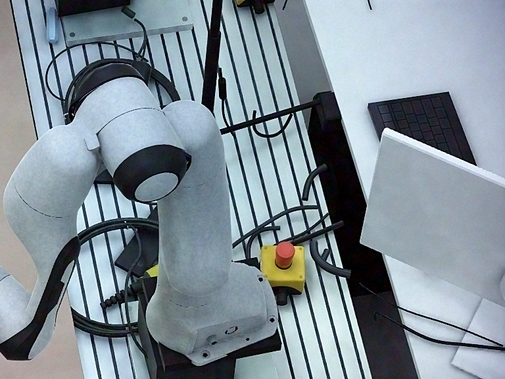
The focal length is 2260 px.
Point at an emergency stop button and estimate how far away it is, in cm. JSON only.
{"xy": [281, 266], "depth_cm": 402.6}
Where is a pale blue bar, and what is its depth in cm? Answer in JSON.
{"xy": [53, 35], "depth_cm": 432.0}
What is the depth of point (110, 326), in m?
3.998
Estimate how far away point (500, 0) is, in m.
4.356
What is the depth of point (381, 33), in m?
4.308
